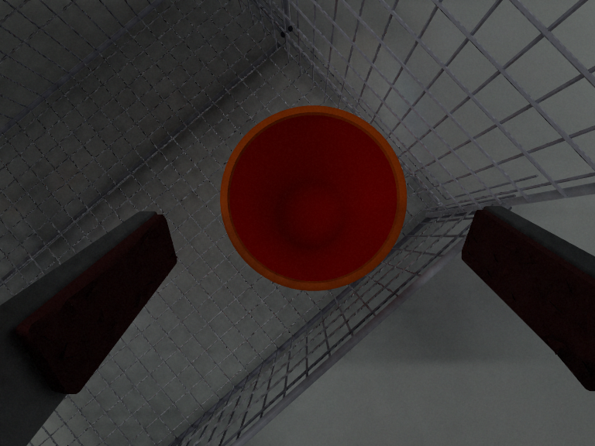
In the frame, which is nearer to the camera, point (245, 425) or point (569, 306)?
point (569, 306)

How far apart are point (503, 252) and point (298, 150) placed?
0.097m

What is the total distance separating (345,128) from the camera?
0.339 ft

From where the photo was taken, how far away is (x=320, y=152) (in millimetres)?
134

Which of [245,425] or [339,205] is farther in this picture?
[339,205]

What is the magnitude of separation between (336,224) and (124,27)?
0.699ft

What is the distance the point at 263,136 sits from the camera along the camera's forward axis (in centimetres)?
10.3

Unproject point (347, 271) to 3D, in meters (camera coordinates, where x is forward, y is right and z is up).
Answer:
(0.100, 0.020, -0.019)

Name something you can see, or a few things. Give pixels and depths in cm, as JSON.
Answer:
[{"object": "orange cup", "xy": [297, 166], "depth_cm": 15.1}]

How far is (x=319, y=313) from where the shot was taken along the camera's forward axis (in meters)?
0.174

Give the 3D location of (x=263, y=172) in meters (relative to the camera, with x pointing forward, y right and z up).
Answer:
(0.129, -0.017, 0.026)

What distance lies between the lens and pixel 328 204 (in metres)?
0.175

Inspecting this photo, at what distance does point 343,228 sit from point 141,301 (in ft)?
0.414

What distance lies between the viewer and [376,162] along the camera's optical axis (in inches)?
4.18

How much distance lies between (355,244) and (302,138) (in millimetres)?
59

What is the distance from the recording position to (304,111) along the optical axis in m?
0.096

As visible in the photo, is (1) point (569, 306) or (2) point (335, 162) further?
(2) point (335, 162)

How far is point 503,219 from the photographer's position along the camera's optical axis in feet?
0.205
